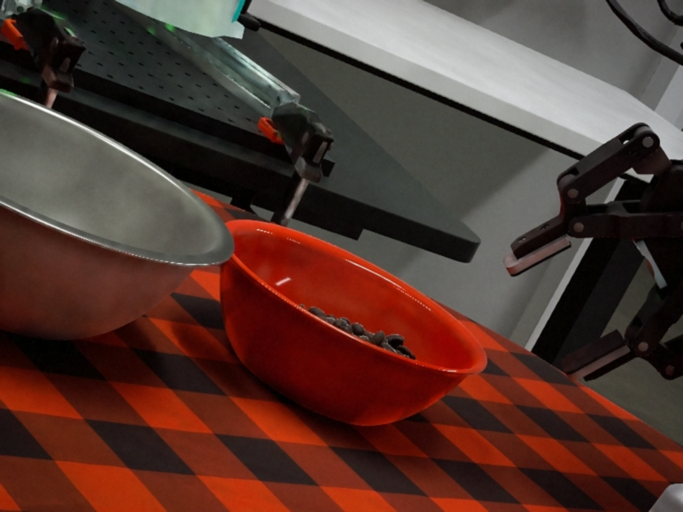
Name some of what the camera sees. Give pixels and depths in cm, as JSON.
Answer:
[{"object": "red bowl", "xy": [356, 293], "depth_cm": 110.9}]

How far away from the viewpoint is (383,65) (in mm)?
2481

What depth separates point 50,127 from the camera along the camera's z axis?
100.9cm

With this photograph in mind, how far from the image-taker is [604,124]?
2.844 m

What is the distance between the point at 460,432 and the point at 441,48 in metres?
1.706

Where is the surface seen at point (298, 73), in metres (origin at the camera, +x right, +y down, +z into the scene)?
(-0.041, -0.174, 1.819)

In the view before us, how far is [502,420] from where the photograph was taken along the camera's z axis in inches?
45.59

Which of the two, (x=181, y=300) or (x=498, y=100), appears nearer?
(x=181, y=300)

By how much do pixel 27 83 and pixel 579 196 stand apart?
0.440 m

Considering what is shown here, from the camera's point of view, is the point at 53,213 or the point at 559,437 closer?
the point at 53,213

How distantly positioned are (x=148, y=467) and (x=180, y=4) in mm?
665

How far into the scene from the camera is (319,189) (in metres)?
1.410

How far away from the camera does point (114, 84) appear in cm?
135.4

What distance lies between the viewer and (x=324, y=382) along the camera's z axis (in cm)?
98.2

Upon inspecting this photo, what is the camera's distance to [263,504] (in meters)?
0.861

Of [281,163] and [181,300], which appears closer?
[181,300]

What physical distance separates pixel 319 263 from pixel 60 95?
28.6 centimetres

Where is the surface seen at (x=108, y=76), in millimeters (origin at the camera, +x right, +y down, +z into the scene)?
(-165, -127, 1360)
